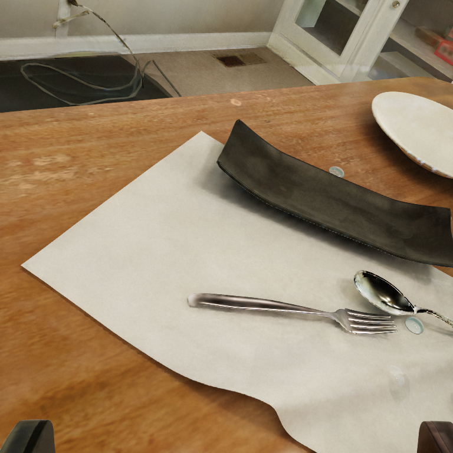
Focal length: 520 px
Input: If the end effector travels 60 cm straight along where it's pointed, does it stop short of the silver fork at (343, 319)? Reply YES or NO.
Output: NO.
Input: How far is it from the fingertips to the silver spoon at (385, 300)? Answer in a sentence.
Output: The distance separating the silver spoon at (385, 300) from the fingertips is 37.8 cm.
Input: How close are the fingertips to the glass pebble at (409, 322), distance-wise? Answer in a sentence.
Output: The distance from the fingertips to the glass pebble at (409, 322) is 36.9 cm.
Input: For alignment with the silver fork at (343, 319), is a rightward move of the end effector required? Reply YES or NO.
Output: YES.
Input: Lateral offset, tool tip to the spot at (216, 419)? Answer in a sentence.
Output: Seen from the wrist camera, the spot at (216, 419) is offset from the fingertips by 0.8 cm left.
